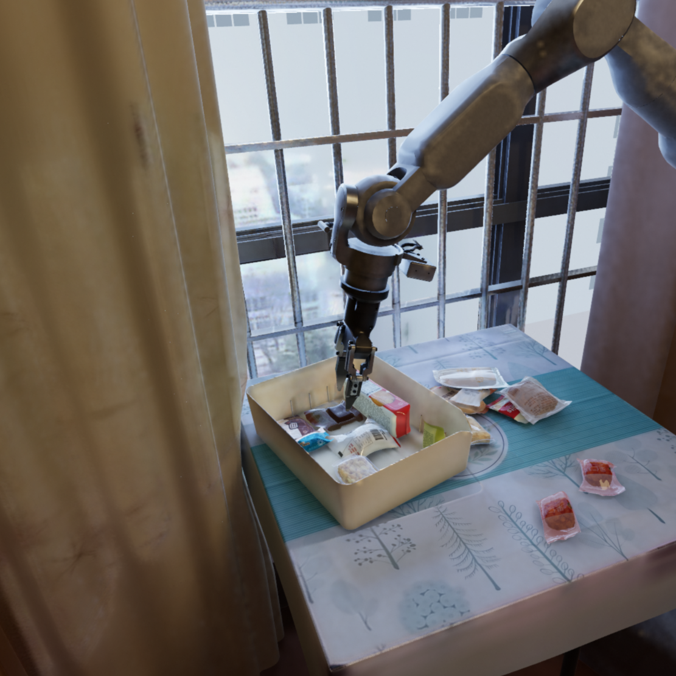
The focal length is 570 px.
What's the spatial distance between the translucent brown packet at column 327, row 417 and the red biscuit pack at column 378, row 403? roughly 10.9 cm
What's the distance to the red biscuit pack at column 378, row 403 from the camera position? I'd estimate 97.4 cm.
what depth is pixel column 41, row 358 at Around 89.8 cm.
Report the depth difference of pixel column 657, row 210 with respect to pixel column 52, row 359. Pixel column 657, row 210 is 29.9 cm farther back.
